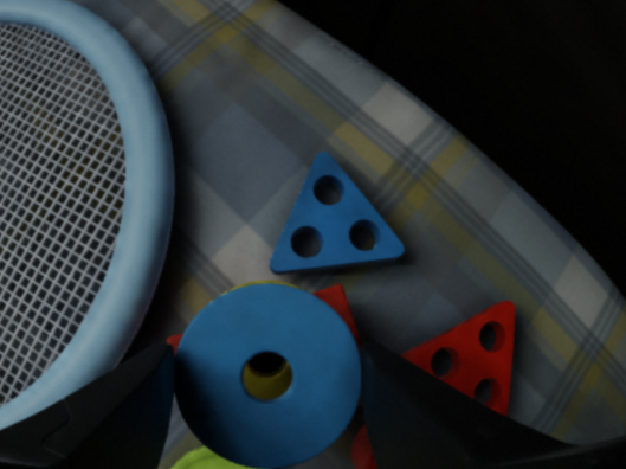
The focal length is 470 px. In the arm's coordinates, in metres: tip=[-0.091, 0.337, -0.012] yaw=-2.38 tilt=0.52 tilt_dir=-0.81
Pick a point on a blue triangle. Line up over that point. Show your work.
Blue triangle: pixel (311, 216)
Spot straight below the gripper: (262, 360)
Gap right in the image ≈ 0.018 m
Gap up in the image ≈ 0.052 m
Image right, in the arm's axes = (cos(yaw), sin(yaw)) = (cos(-2.38), sin(-2.38)) = (-0.724, -0.690)
Image up, in the arm's axes = (-sin(yaw), cos(yaw)) = (0.690, -0.724)
Move = gap right × image right + gap up × image up = 0.018 × (-0.724, -0.690) + 0.052 × (0.690, -0.724) = (0.023, -0.050) m
Goal = tip + move = (-0.091, 0.337) + (0.023, -0.050) = (-0.068, 0.287) m
Distance to move = √(0.023² + (-0.050)²) = 0.055 m
Lined up already (within 0.02 m)? 0.055 ≥ 0.02, so no
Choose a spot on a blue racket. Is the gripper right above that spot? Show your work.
Blue racket: pixel (140, 274)
Spot straight below the gripper: (262, 360)
Gap right in the image ≈ -0.043 m
Gap up in the image ≈ 0.029 m
Image right, in the arm's axes = (cos(yaw), sin(yaw)) = (cos(-2.38), sin(-2.38)) = (-0.724, -0.690)
Image up, in the arm's axes = (-sin(yaw), cos(yaw)) = (0.690, -0.724)
Move = gap right × image right + gap up × image up = -0.043 × (-0.724, -0.690) + 0.029 × (0.690, -0.724) = (0.051, 0.009) m
Goal = tip + move = (-0.091, 0.337) + (0.051, 0.009) = (-0.040, 0.346) m
Distance to move = √(0.051² + 0.009²) = 0.052 m
Lined up (within 0.02 m)? 0.052 ≥ 0.02, so no
